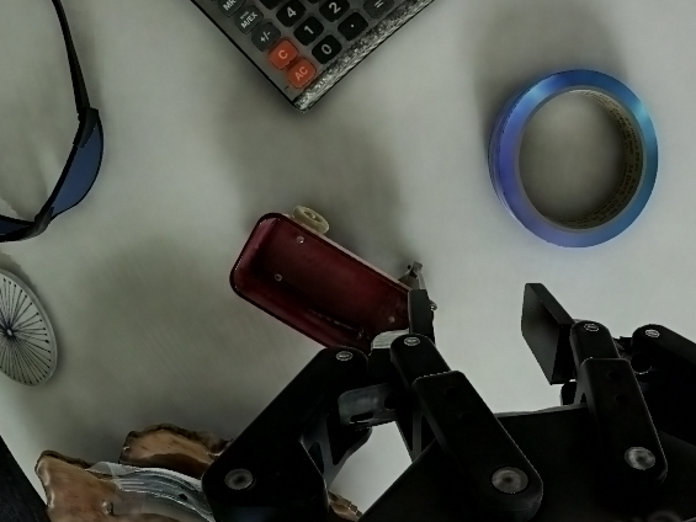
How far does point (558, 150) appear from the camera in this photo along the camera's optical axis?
23.3cm

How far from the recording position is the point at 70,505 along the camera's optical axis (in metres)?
0.309

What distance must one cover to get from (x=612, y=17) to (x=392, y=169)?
0.531 ft

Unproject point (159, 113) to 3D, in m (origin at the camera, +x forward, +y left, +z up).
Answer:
(0.245, 0.114, 0.086)

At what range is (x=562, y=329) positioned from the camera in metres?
0.124

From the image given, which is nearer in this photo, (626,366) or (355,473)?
(626,366)

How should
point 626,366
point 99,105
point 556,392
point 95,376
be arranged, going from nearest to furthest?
1. point 626,366
2. point 99,105
3. point 556,392
4. point 95,376

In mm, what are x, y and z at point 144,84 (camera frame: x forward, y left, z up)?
(240, 124, 104)

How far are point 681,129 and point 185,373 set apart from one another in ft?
1.207

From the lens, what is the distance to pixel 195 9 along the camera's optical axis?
224mm

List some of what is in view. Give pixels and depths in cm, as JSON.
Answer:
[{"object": "long grey plastic packaging", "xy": [178, 493], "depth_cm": 28.4}, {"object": "dark sunglasses", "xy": [67, 196], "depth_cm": 23.2}]

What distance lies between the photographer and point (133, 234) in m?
0.270

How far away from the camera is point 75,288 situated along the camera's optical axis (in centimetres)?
28.7

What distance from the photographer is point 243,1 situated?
0.207m

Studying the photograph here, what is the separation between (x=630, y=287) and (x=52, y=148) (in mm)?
395

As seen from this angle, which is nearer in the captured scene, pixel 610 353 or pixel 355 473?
pixel 610 353

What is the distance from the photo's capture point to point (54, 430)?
337 millimetres

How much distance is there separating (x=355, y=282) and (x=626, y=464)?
187 millimetres
